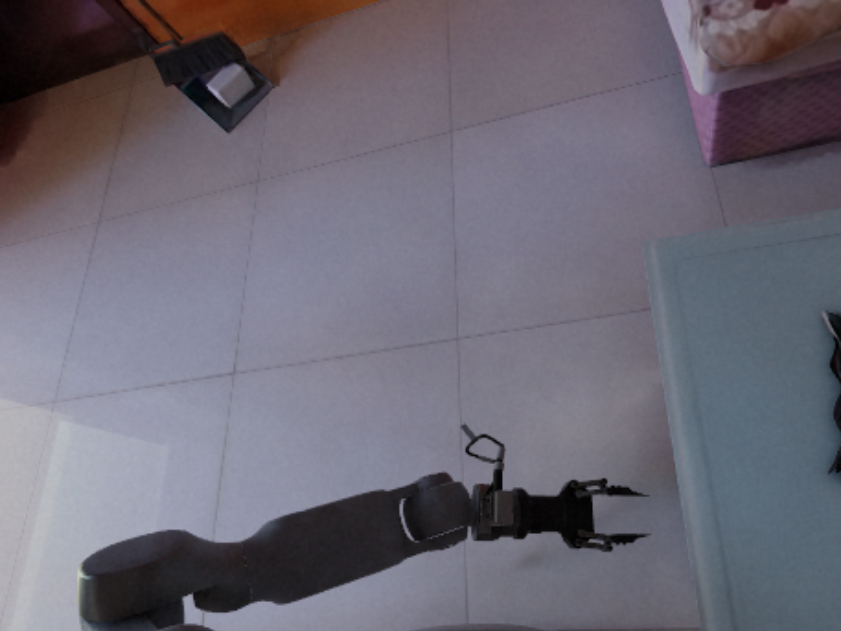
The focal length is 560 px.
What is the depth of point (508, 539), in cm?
108.3
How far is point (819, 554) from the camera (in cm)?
56.0
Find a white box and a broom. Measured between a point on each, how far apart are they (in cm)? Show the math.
White box: pixel (236, 80), depth ≈ 173.6 cm
Broom: pixel (219, 48), depth ≈ 171.8 cm
Offset across the image ≈ 9.8 cm
Depth offset = 173.6 - 171.8 = 1.8 cm
Straight-line distance = √(offset across the image² + depth offset²) = √(9.8² + 1.8²) = 10.0 cm
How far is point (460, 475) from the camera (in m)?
1.155
